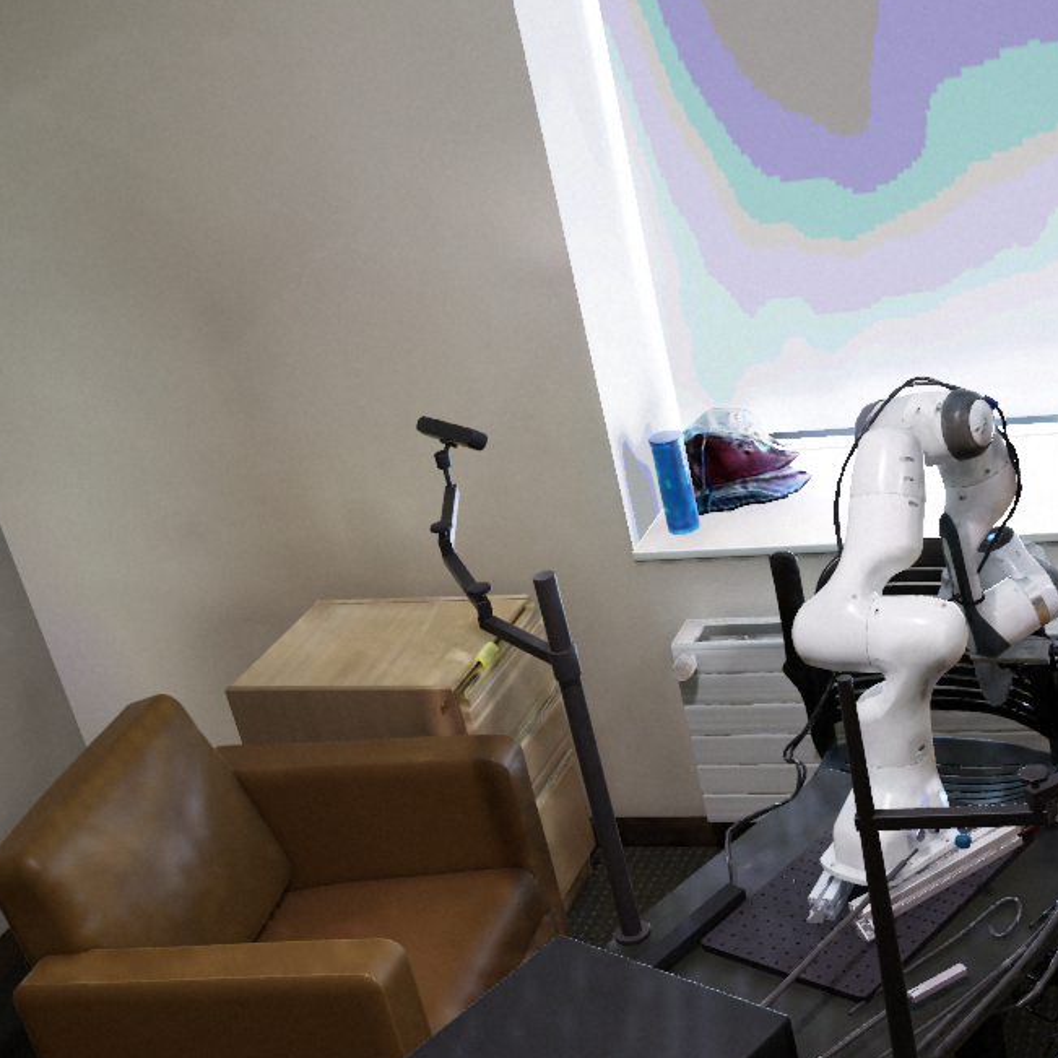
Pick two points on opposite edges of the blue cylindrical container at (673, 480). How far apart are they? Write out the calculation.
Actual size ≈ 22.6 cm
Endpoints: (664, 431), (684, 534)
Size in the image = √((684 - 664)² + (534 - 431)²) = 105 px
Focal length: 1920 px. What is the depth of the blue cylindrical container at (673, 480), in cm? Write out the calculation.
Distance = focal length × actual size / size in the image = 1920 × 22.6 / 105 = 413.3 cm
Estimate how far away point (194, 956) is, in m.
3.211
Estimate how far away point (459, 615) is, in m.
4.094
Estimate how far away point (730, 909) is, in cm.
289.4
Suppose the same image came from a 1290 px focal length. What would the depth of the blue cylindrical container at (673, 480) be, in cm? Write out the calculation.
Distance = focal length × actual size / size in the image = 1290 × 22.6 / 105 = 277.7 cm
